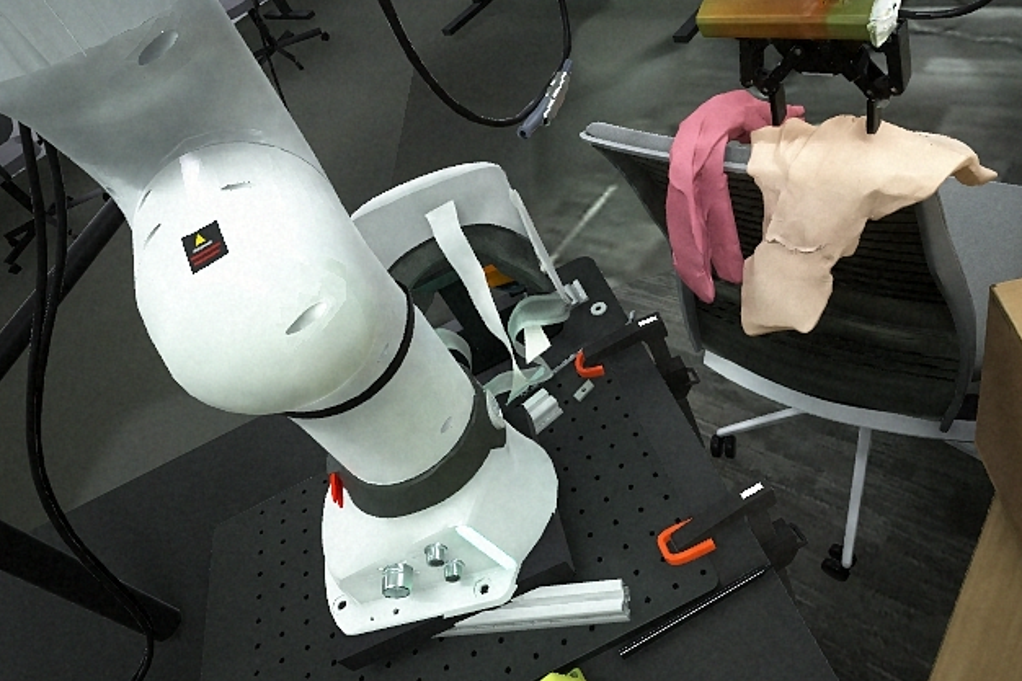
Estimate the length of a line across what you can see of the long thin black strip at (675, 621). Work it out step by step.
Physical span ≈ 14.0 cm
Endpoints: (620, 655), (773, 563)
Apparent span = √((773 − 620)² + (655 − 563)²) = 179 px
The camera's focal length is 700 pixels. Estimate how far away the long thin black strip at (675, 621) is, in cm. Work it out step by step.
Distance from the camera = focal length × physical span ÷ apparent span = 700 × 14.0 ÷ 179 = 54.7 cm
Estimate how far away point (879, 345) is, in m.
1.036
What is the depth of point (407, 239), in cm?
67.1
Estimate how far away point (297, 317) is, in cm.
31.3
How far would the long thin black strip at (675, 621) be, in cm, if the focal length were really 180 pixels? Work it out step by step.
Distance from the camera = focal length × physical span ÷ apparent span = 180 × 14.0 ÷ 179 = 14.1 cm
